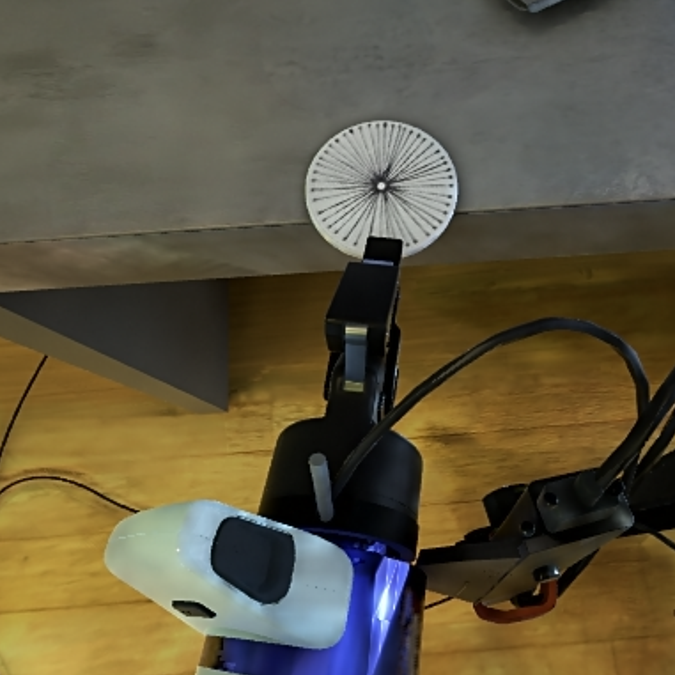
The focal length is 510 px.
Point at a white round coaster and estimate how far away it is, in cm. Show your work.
Location: (383, 181)
Opposite edges: (304, 189), (456, 189)
Size in pixels = 456 - 304 = 152 px
Real size ≈ 10.2 cm
Distance = focal length * real size / size in pixels = 510 * 10.2 / 152 = 34.2 cm
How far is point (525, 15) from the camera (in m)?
0.385
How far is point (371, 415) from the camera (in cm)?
23.1
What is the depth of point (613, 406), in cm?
107.0
